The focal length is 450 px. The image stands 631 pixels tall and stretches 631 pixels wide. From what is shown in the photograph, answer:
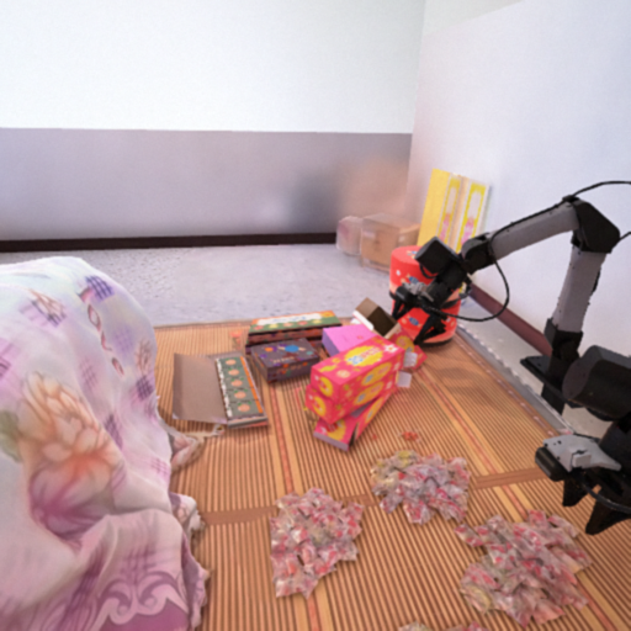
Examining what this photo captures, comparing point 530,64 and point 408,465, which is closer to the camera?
point 408,465

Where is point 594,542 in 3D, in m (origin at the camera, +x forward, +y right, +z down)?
(0.705, 0.440, 0.358)

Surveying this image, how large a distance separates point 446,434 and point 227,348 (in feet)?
2.044

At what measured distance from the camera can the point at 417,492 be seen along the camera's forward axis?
30.65 inches

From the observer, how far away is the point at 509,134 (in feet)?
7.542

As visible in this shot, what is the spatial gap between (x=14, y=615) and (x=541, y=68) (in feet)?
8.240

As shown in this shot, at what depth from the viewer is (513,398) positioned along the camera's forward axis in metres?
1.038

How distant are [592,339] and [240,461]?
5.298 feet

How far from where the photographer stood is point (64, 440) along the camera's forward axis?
18.80 inches

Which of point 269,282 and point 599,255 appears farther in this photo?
point 269,282

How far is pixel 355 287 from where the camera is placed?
285.1cm

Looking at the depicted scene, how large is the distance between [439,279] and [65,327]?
0.808 meters

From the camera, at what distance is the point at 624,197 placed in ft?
5.400

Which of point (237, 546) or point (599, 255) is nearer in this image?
point (237, 546)

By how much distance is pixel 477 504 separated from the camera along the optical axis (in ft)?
2.527

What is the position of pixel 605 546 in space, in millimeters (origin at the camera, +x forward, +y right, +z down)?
(699, 453, 361)

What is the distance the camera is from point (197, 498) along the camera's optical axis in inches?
30.23

